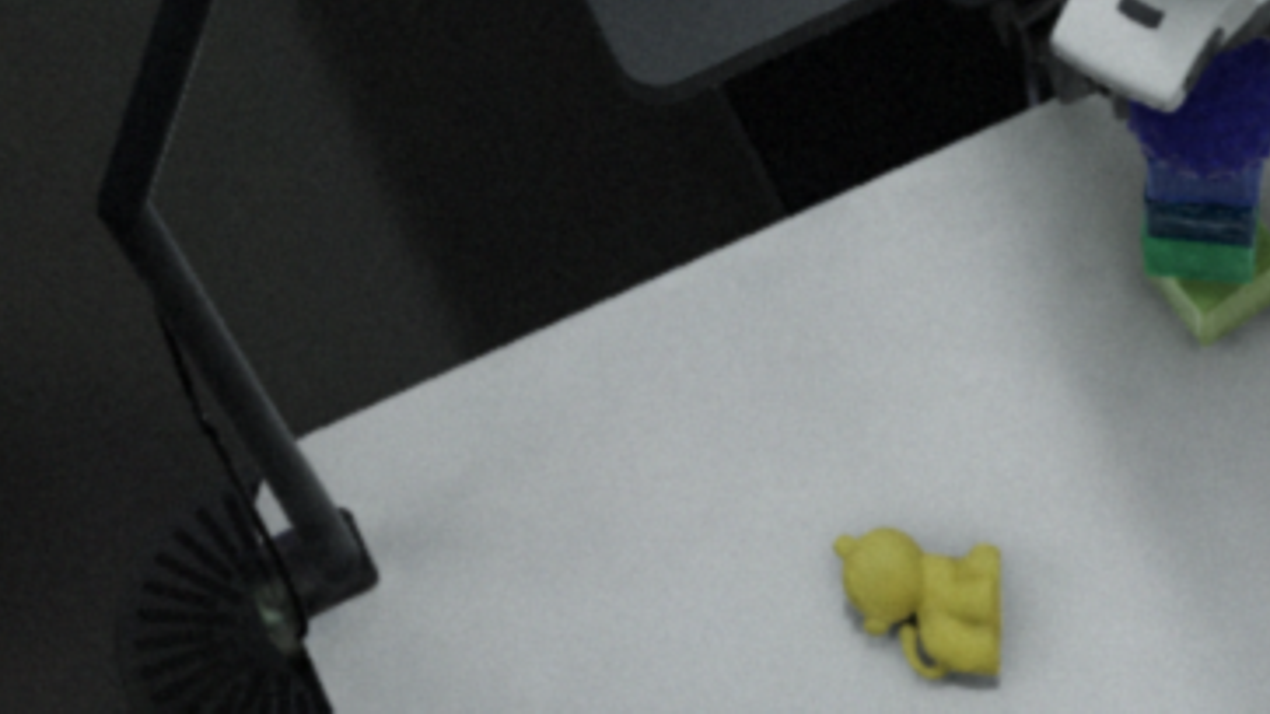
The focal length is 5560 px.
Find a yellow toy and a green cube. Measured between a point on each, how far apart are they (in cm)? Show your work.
Yellow toy: pixel (963, 617), depth ≈ 279.7 cm
Green cube: pixel (1191, 257), depth ≈ 280.0 cm
Gap in the image plane ≈ 21.4 cm
Depth gap = 280.0 − 279.7 = 0.3 cm
Straight-line distance = √(gap in the image plane² + depth gap²) = √(21.4² + 0.3²) = 21.4 cm
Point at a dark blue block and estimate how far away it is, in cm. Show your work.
Location: (1163, 218)
Edge pixels: (1144, 209), (1255, 225)
Size in pixels = √((1255 − 1144)² + (225 − 209)²) = 112 px
Actual size ≈ 5.5 cm
Distance = focal length × actual size ÷ size in pixels = 5560 × 5.5 ÷ 112 = 273.0 cm
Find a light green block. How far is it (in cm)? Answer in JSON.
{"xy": [1194, 302], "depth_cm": 282.4}
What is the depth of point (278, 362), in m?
3.539
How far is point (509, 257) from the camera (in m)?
3.558
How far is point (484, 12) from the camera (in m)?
3.621
